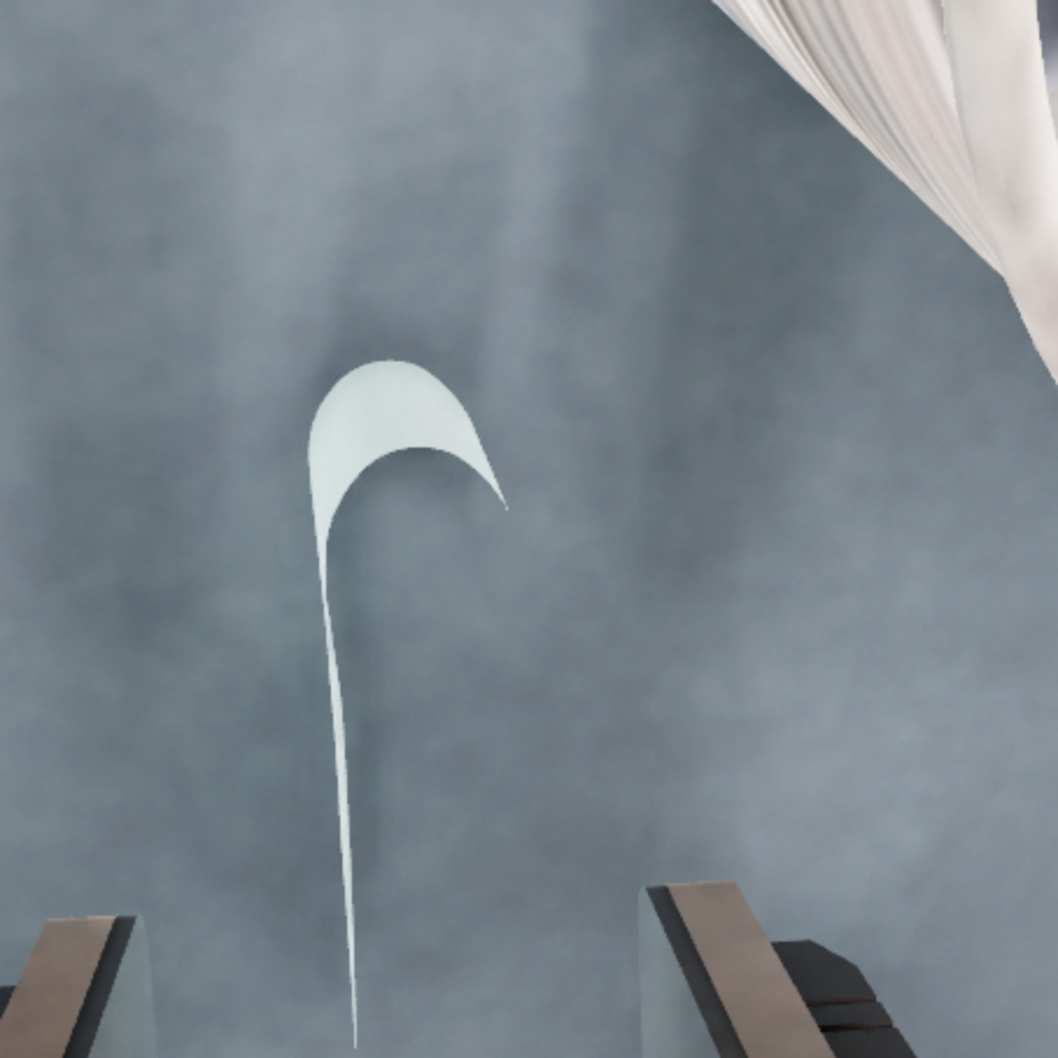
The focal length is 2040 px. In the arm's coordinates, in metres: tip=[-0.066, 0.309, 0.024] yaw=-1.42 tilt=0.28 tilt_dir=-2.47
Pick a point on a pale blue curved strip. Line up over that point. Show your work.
Pale blue curved strip: pixel (383, 413)
Going straight down, the gripper lands at: (348, 867)
Offset right in the picture ≈ 0.004 m
Offset up in the picture ≈ 0.042 m
Picture right, in the arm's axes = (cos(yaw), sin(yaw)) = (cos(-1.42), sin(-1.42)) = (0.150, -0.989)
Picture up, in the arm's axes = (-sin(yaw), cos(yaw)) = (0.989, 0.150)
Move = offset right × picture right + offset up × picture up = 0.004 × (0.150, -0.989) + 0.042 × (0.989, 0.150) = (0.042, 0.002) m
Target = tip + move = (-0.066, 0.309) + (0.042, 0.002) = (-0.024, 0.311) m
Distance to move = √(0.042² + 0.002²) = 0.042 m
Lined up to begin with (within 0.02 m)? 0.042 ≥ 0.02, so no
